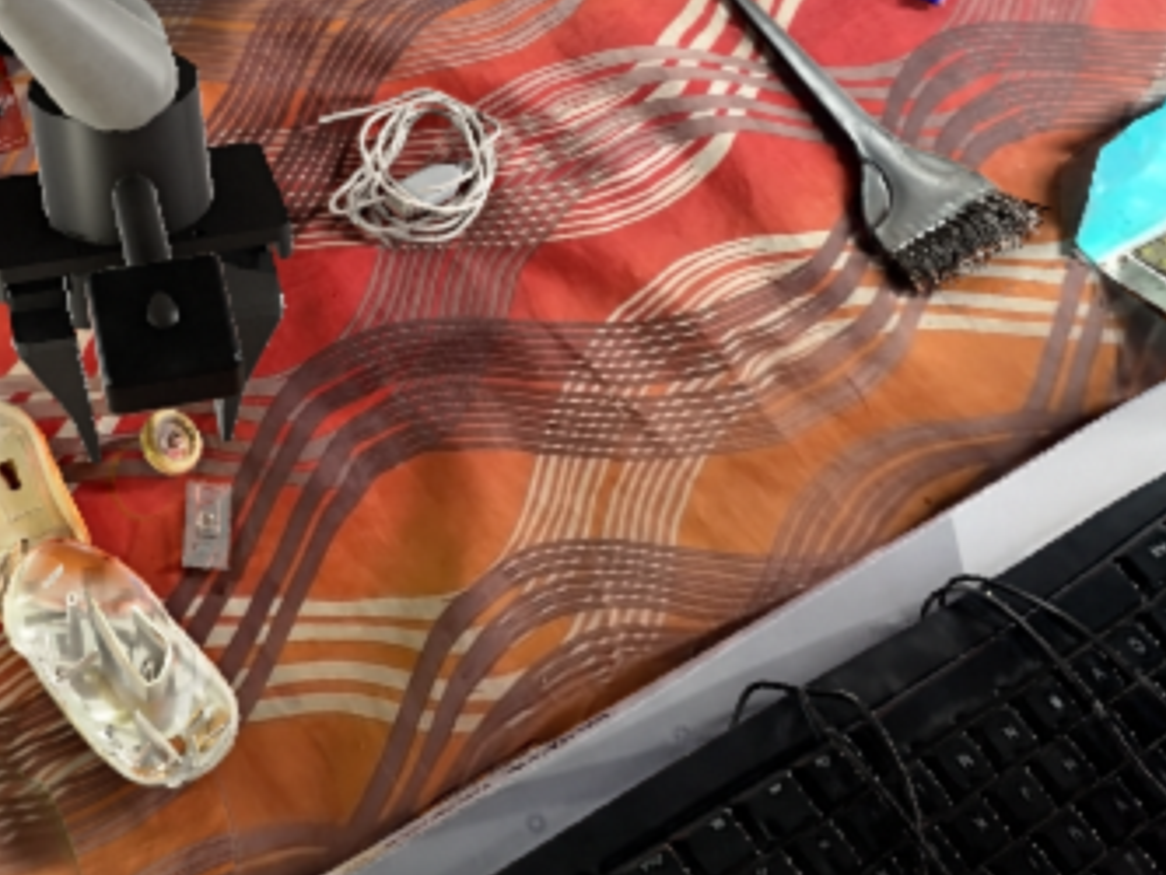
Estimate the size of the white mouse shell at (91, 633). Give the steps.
True size ~ 10.1 cm
Endpoints: (24, 554), (206, 769)
Apparent size = sqrt((206 - 24)**2 + (769 - 554)**2) = 282 px
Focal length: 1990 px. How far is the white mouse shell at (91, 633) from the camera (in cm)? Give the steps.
Distance = focal length * true size / apparent size = 1990 * 10.1 / 282 = 71.3 cm
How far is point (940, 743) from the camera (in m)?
0.679
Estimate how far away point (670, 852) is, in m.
0.647
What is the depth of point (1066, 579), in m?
0.711
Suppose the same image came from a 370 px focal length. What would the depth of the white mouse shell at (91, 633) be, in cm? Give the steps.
Distance = focal length * true size / apparent size = 370 * 10.1 / 282 = 13.3 cm
